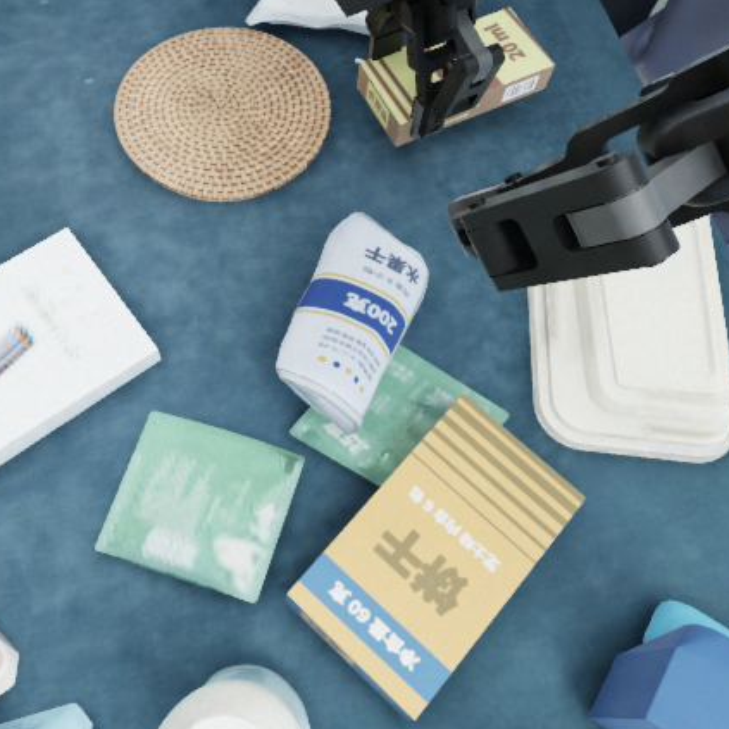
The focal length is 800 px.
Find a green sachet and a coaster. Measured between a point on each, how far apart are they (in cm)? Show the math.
Green sachet: at (202, 488), depth ≈ 46.5 cm
Coaster: at (219, 100), depth ≈ 58.8 cm
Offset in the image plane ≈ 26.0 cm
Depth offset = 58.8 − 46.5 = 12.3 cm
Total distance = √(offset in the image plane² + depth offset²) = √(26.0² + 12.3²) = 28.8 cm
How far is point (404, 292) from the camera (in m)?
0.471
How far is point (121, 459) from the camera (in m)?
0.480
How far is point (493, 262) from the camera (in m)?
0.222
